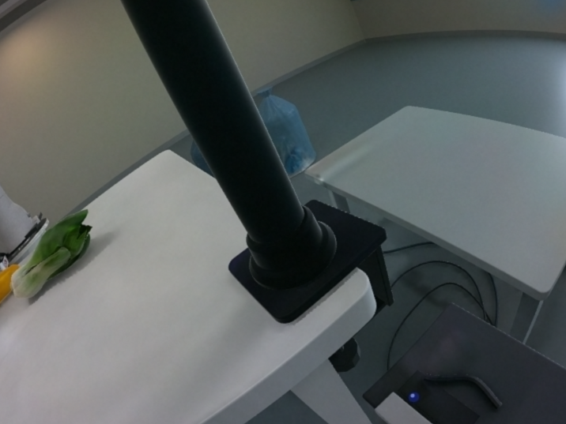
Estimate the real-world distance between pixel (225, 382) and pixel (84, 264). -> They're about 11.8 in apart.
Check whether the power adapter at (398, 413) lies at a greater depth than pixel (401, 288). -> no
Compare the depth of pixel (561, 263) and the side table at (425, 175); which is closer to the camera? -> Going with pixel (561, 263).
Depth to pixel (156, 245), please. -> It's about 11.7 in away.
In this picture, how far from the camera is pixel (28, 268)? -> Pixel (28, 268) sits about 12.7 in away.
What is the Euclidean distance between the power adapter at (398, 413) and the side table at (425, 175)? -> About 23.0 in, straight-line.
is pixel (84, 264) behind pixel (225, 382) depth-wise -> yes
